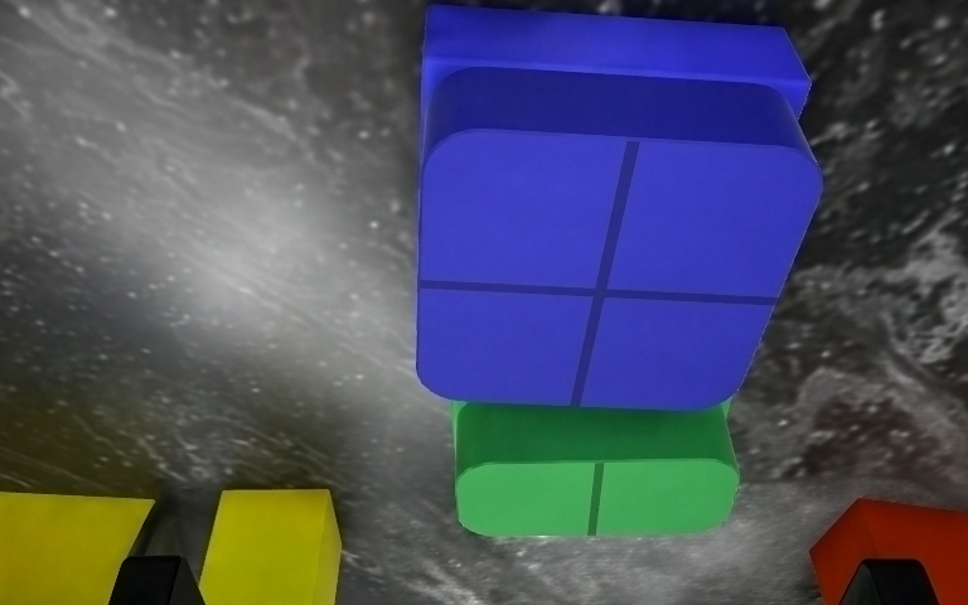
Operator: For my lab report, what is the width of the blue toy brick at (547, 285) (millimeters)? Digits only.
Robot: 61
